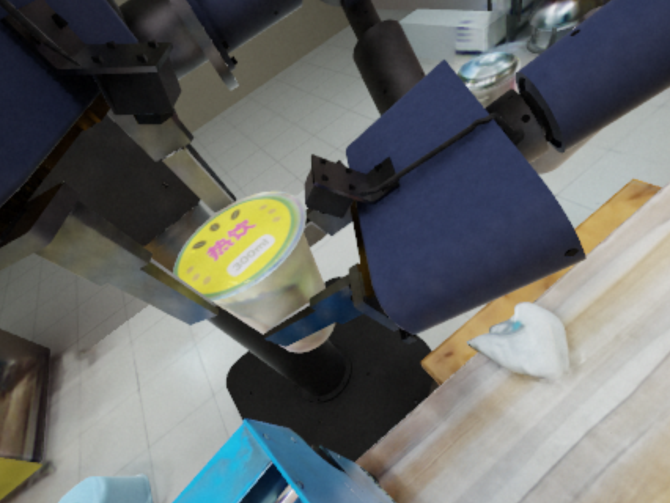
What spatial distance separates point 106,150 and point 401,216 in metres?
0.394

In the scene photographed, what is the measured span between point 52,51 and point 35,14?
1.3cm

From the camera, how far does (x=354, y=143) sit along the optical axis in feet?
0.797

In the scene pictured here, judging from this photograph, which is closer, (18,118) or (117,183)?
(18,118)

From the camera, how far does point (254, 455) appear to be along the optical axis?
23.9 centimetres

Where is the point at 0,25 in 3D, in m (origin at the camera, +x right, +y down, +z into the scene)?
(-0.109, -0.073, 0.126)

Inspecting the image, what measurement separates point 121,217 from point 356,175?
37.9 centimetres

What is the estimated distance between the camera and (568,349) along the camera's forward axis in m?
0.517

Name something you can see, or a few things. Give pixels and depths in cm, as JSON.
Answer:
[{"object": "sealed cup", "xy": [228, 258], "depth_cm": 20.2}, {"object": "white rag", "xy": [537, 327], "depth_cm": 52.8}]

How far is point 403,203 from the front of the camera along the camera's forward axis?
17.4cm

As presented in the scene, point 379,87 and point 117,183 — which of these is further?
point 379,87

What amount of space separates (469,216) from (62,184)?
15.2cm

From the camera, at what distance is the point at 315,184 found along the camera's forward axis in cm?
17.7

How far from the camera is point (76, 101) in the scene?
0.143m

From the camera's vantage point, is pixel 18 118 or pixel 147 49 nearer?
pixel 18 118

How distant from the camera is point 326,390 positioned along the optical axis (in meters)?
0.947

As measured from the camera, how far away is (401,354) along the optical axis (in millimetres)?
968

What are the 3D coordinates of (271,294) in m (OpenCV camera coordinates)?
(-0.036, 0.028, 0.202)
